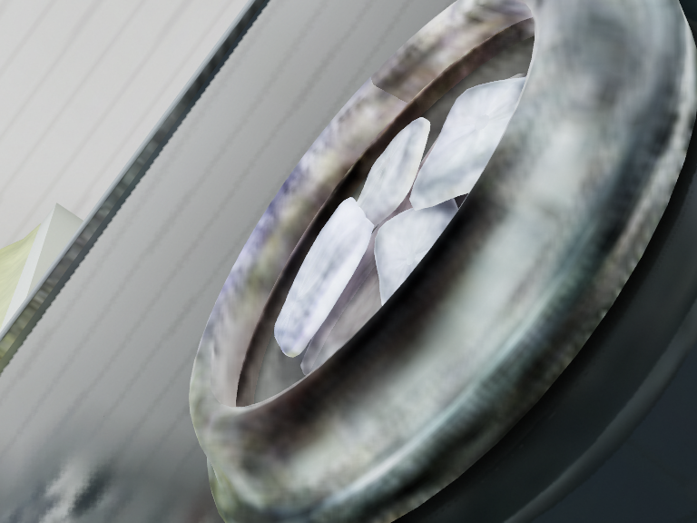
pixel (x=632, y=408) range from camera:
110 millimetres
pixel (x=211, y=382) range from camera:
177 millimetres
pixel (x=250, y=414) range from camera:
145 millimetres
